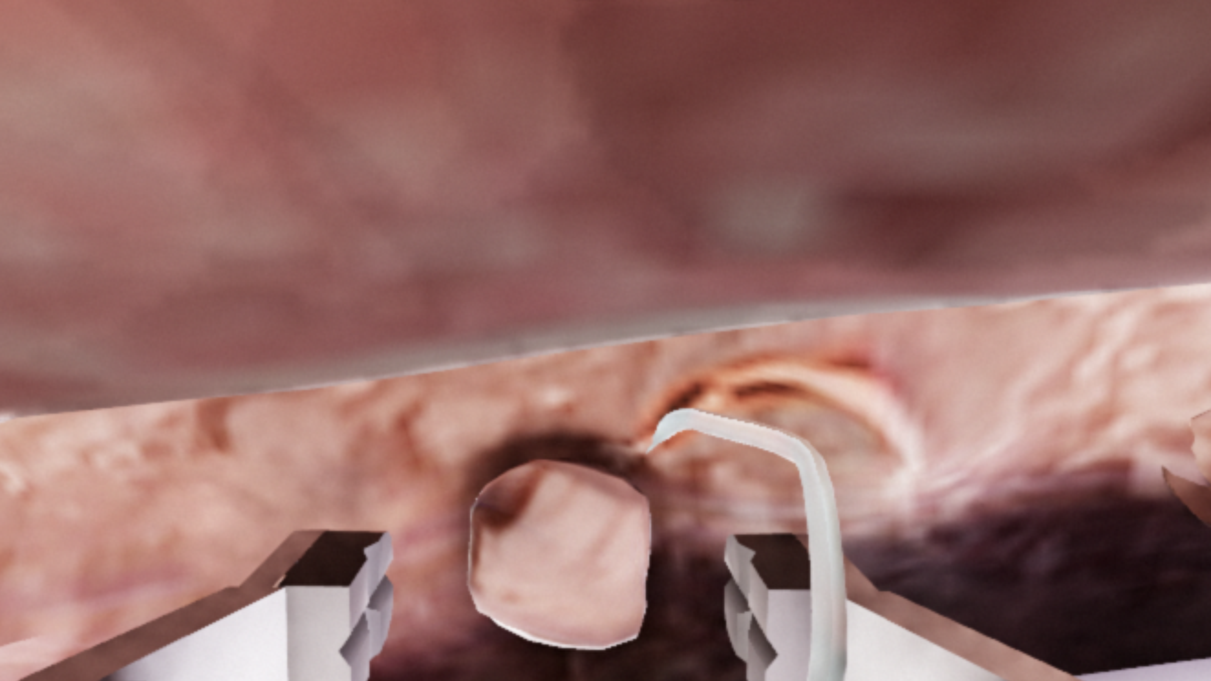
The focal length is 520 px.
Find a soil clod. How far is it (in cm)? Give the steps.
Pixel: (557, 515)
Edges: (552, 646), (565, 457)
Apparent size = sqrt((565 - 552)**2 + (646 - 457)**2) = 189 px
Physical size ~ 3.4 cm
Depth = focal length * physical size / apparent size = 520 * 3.4 / 189 = 9.4 cm
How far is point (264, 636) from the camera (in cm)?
6.6
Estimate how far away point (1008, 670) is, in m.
0.053
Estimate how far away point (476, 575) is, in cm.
9.0
